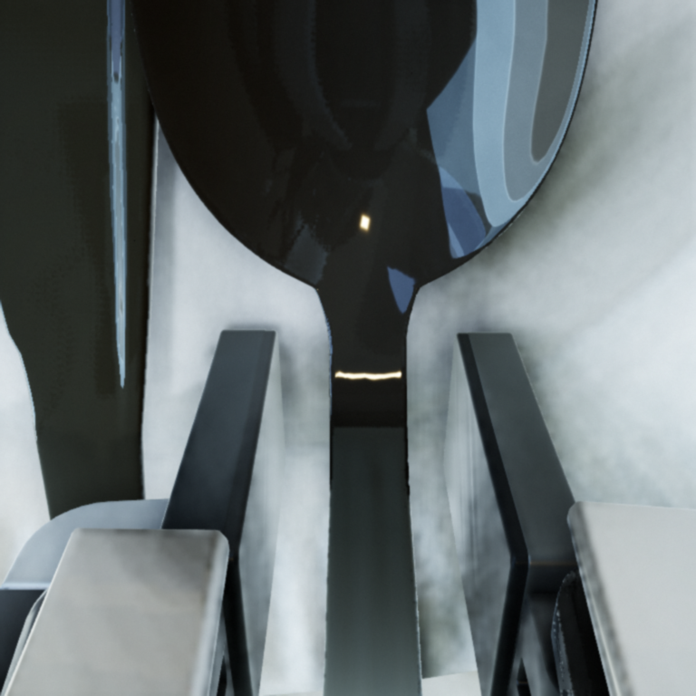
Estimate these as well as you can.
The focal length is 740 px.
Operator: Under 20 centimetres from the camera, the point at (437, 630)?
Robot: yes
Operator: Report the depth value at the point at (387, 115).
Robot: around 7.2 centimetres
Operator: what is distance of the point at (433, 47) to the camera
Robot: around 6.7 centimetres
Operator: How much distance separates the camera from the point at (681, 394)?
Robot: around 9.1 centimetres
Operator: Depth of the point at (351, 356) from the viewer?
Robot: around 7.7 centimetres
